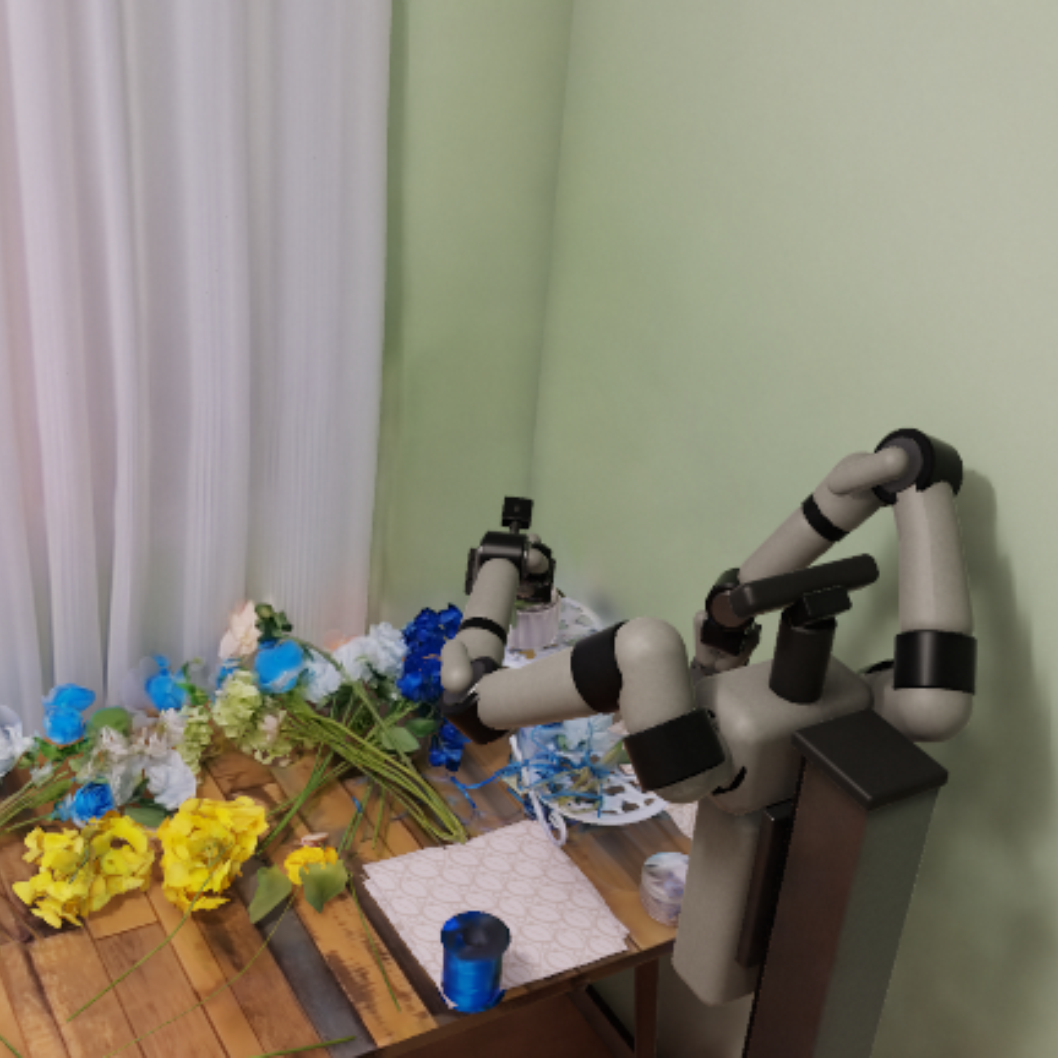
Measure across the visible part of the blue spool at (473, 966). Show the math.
Physical span ~ 12.5 cm
Endpoints: (469, 1013), (478, 911)
Apparent span = sqrt((478 - 469)**2 + (1013 - 911)**2) = 102 px
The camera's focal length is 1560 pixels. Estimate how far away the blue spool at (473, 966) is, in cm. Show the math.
Distance = focal length * physical span / apparent span = 1560 * 12.5 / 102 = 191.2 cm
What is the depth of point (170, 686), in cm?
241.3
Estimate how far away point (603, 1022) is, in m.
2.83
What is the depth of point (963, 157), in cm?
174.4
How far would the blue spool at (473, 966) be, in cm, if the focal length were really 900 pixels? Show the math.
Distance = focal length * physical span / apparent span = 900 * 12.5 / 102 = 110.3 cm
